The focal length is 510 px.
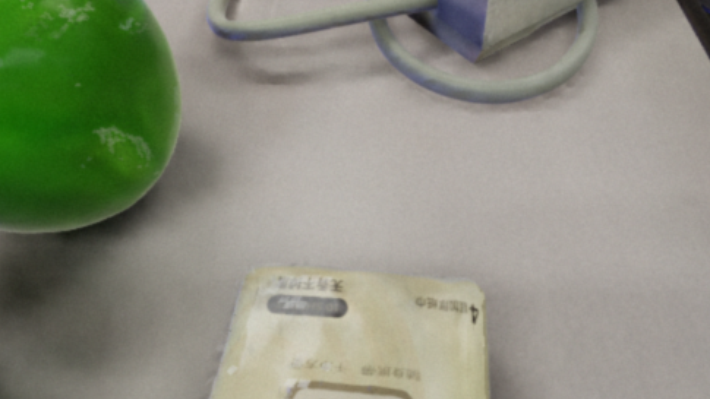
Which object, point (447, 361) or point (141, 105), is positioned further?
point (141, 105)

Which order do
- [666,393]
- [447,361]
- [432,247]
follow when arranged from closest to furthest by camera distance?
1. [447,361]
2. [666,393]
3. [432,247]

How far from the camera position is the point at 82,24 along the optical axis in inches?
4.55

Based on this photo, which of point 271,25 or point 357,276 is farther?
point 271,25

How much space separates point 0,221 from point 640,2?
9.31 inches

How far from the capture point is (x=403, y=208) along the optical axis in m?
0.15

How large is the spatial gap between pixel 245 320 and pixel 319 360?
0.72 inches

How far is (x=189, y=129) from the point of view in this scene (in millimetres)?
185

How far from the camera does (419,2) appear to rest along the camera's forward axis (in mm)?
190

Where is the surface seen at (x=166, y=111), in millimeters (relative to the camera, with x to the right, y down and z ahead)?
(-51, -24, 142)

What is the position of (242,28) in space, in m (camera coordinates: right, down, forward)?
(-0.041, -0.062, 0.190)

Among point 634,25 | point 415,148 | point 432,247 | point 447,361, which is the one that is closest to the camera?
point 447,361

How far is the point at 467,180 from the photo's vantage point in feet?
0.52

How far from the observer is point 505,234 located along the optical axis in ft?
0.47

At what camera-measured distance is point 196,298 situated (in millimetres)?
141

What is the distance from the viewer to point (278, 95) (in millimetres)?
192

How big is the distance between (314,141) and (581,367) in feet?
0.35

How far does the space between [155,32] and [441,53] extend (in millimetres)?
106

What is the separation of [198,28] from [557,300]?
0.18 meters

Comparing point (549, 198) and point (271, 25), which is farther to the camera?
point (271, 25)

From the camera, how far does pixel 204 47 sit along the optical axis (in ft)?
0.71

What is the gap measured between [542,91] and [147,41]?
0.406ft

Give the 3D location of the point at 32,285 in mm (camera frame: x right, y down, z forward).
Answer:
(-92, 25, 149)
